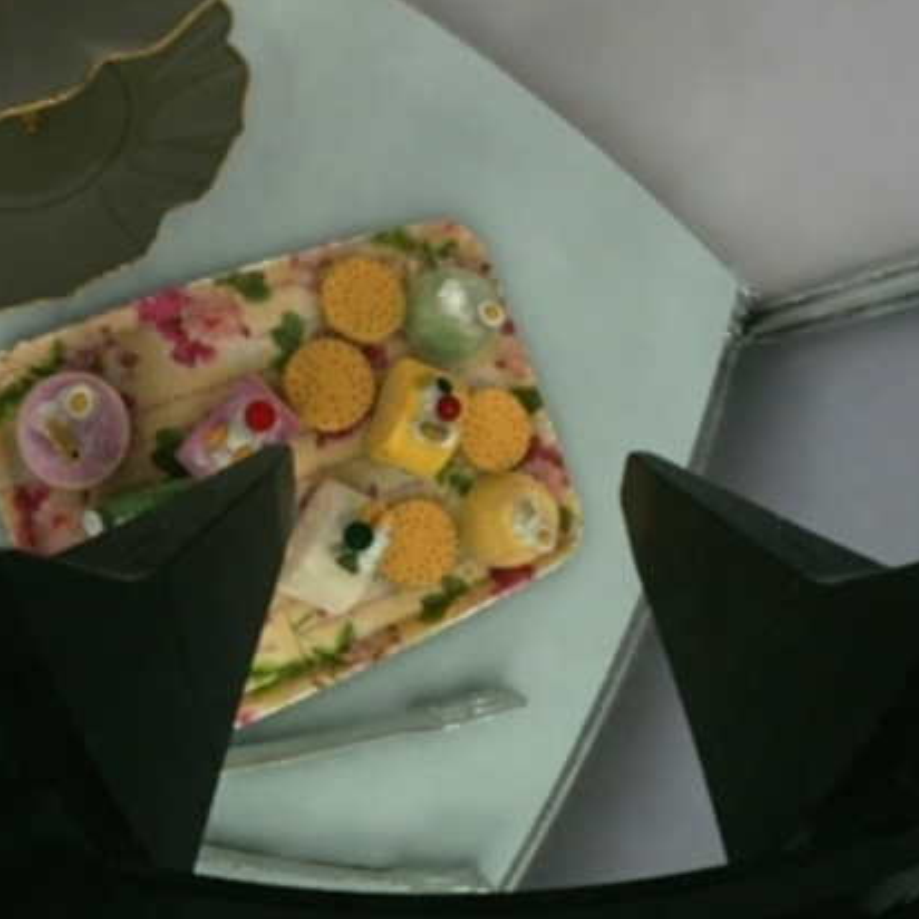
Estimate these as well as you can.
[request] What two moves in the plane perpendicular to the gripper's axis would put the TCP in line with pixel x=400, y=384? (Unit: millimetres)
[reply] In the tool frame, pointing the fingers straight at pixel x=400, y=384 calls for a shift of 16 millimeters to the left and 58 millimeters down.
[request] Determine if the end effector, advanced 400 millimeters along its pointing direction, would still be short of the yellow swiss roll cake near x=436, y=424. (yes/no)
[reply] No.
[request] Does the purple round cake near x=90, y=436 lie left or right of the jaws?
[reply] Left, no doubt.
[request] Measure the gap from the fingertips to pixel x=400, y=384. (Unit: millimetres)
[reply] About 206 millimeters straight-line.
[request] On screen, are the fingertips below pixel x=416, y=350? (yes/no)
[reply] Yes.
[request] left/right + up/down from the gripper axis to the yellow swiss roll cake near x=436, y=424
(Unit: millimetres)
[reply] The in-plane displacement from the gripper axis to the yellow swiss roll cake near x=436, y=424 amounts to 1 millimeter to the right and 69 millimeters down.
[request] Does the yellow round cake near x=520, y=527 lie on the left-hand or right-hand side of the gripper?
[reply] Going by the photo, right.
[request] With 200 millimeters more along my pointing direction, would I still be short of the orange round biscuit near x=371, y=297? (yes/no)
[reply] Yes.
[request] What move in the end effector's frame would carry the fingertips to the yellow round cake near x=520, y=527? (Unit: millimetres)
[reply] The TCP reaches the yellow round cake near x=520, y=527 after a tool-frame translation of 47 millimeters to the right, 129 millimeters down and 175 millimeters forward.
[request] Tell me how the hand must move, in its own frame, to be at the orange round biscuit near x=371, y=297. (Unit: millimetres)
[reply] Measured from the fingertips in the end effector's frame, the orange round biscuit near x=371, y=297 lies 33 millimeters to the left, 22 millimeters down and 235 millimeters forward.
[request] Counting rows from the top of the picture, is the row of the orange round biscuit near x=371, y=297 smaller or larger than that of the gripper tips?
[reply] The row number is smaller for the orange round biscuit near x=371, y=297.
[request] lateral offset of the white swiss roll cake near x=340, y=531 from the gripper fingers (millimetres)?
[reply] For the white swiss roll cake near x=340, y=531: 42 millimeters to the left.
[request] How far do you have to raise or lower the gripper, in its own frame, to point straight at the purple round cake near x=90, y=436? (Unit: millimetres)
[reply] The TCP, moving up or down in the tool frame to center on the purple round cake near x=90, y=436, needs to go 54 millimeters down.
